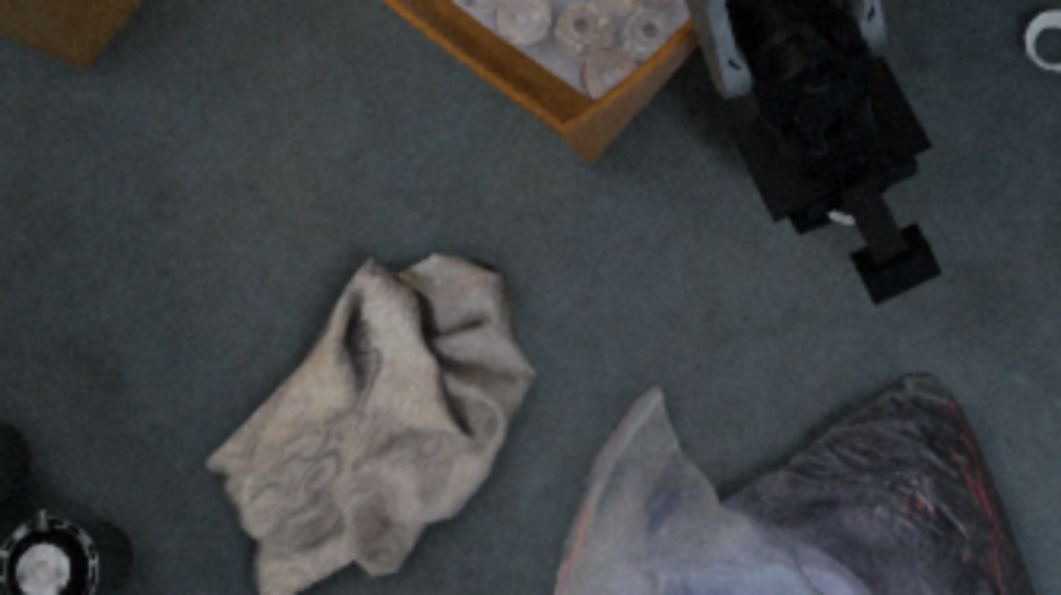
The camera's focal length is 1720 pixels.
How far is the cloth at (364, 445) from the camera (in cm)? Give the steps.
Physical size: about 24.6 cm
Edge pixels: (256, 582), (503, 272)
Size in the image = sqrt((503 - 256)^2 + (582 - 272)^2) = 396 px
Distance = focal length * physical size / size in the image = 1720 * 24.6 / 396 = 106.8 cm
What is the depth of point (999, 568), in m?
1.046
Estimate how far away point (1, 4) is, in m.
1.111
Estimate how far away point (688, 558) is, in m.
1.028
